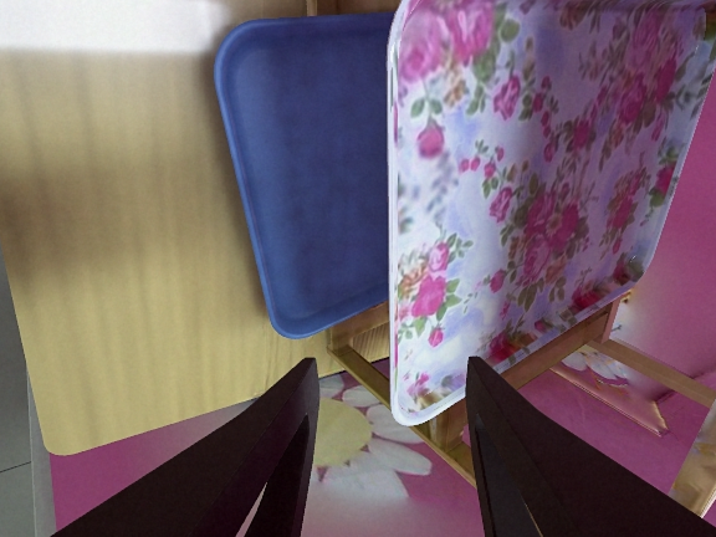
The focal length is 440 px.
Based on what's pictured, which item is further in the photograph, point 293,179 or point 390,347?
point 293,179

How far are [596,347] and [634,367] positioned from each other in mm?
38

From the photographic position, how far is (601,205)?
0.297 metres

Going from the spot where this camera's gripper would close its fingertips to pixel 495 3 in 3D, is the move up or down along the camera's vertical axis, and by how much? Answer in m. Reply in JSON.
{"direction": "up", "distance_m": 0.138}

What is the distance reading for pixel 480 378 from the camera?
9.6 cm

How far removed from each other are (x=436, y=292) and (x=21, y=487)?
1.305m

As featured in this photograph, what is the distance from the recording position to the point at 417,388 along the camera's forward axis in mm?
255

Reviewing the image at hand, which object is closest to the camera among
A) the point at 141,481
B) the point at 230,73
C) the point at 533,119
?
the point at 141,481

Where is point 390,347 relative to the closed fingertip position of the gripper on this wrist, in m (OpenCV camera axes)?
(0.007, 0.009, 0.090)

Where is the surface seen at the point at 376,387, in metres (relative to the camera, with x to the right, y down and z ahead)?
(0.016, 0.103, 0.376)

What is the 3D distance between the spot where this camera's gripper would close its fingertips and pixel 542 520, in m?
0.060

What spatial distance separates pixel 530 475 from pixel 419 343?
0.175 meters

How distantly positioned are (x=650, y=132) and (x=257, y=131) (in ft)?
0.902

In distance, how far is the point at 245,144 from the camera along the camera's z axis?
286 mm

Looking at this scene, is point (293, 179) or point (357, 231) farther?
point (357, 231)

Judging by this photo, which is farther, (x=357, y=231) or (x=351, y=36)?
(x=357, y=231)

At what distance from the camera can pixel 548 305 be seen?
0.311 m

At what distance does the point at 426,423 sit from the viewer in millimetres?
338

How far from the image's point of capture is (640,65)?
0.256m

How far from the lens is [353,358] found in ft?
1.346

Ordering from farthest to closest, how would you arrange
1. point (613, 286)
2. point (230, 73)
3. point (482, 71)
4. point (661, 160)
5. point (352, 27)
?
point (613, 286) → point (661, 160) → point (352, 27) → point (230, 73) → point (482, 71)

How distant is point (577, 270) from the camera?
31.6cm

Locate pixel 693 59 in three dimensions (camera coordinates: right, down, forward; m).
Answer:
(0.237, -0.148, 0.289)

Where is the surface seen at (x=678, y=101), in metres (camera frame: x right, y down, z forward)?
(0.235, -0.123, 0.302)

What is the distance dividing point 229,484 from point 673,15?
1.123ft

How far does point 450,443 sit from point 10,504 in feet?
4.130

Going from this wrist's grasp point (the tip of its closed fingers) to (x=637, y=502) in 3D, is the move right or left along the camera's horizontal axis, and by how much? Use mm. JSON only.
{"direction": "right", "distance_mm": 26}
